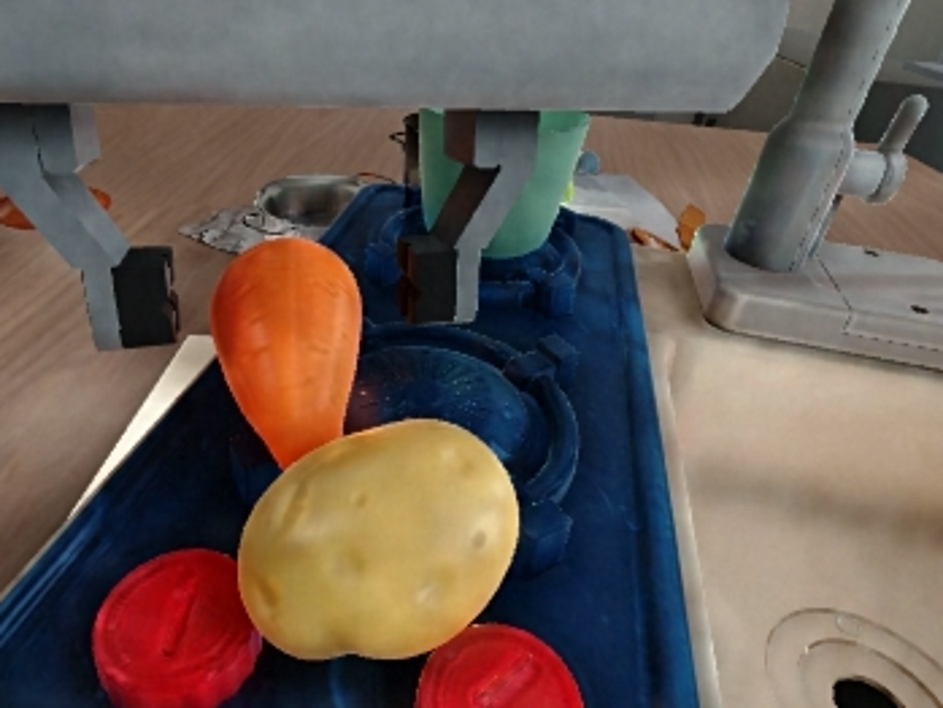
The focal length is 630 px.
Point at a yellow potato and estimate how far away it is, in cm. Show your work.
Location: (441, 503)
Opposite edges: (241, 539), (516, 539)
Apparent size = 516 - 241 = 275 px
Physical size ≈ 4.1 cm
Depth = focal length × physical size / apparent size = 630 × 4.1 / 275 = 9.4 cm
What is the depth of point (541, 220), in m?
0.199
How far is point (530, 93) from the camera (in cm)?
11.9
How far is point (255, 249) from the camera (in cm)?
13.5
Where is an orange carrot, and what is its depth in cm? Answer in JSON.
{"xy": [266, 339], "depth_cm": 12.1}
